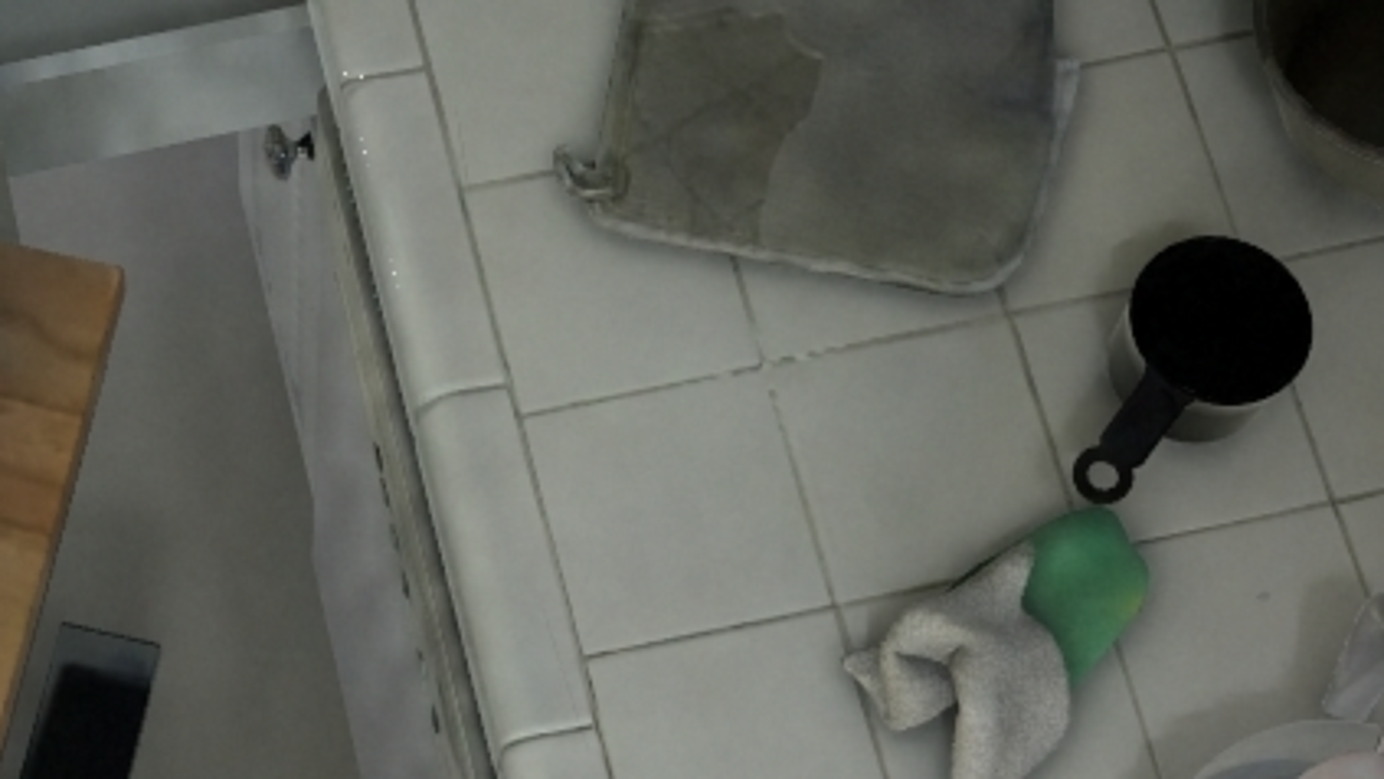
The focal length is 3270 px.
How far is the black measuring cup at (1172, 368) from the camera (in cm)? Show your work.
Real span ≈ 7.3 cm
Edges: (1121, 317), (1235, 431)
Apparent span = √((1235 - 1121)² + (431 - 317)²) = 161 px
Depth = focal length · real span / apparent span = 3270 · 7.3 / 161 = 148.3 cm
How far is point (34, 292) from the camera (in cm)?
152.8
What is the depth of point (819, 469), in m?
1.425
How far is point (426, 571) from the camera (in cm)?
148.4
